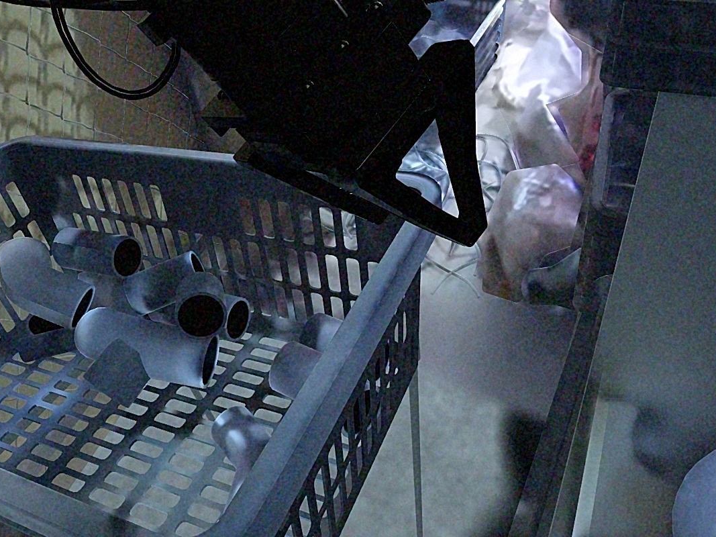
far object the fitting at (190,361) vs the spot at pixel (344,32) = The fitting at (190,361)
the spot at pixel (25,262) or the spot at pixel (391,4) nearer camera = The spot at pixel (391,4)
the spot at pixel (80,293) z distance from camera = 55.1 cm
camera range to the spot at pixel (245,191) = 50.5 cm
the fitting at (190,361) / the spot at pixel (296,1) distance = 35.2 cm
